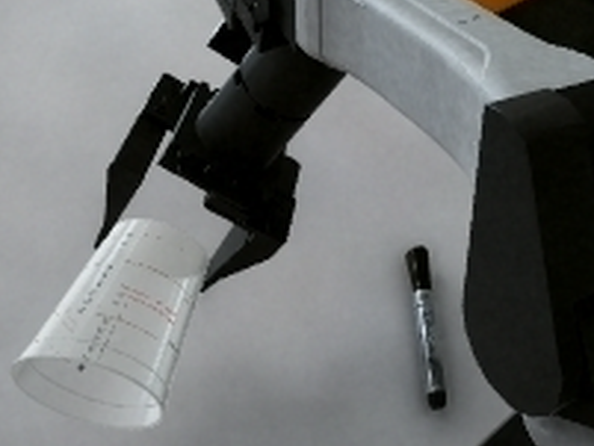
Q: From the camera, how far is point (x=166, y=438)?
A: 61.8cm
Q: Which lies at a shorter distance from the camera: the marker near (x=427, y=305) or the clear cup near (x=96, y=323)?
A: the clear cup
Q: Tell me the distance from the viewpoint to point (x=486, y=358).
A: 33.4cm
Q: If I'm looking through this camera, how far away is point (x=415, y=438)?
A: 64.3cm
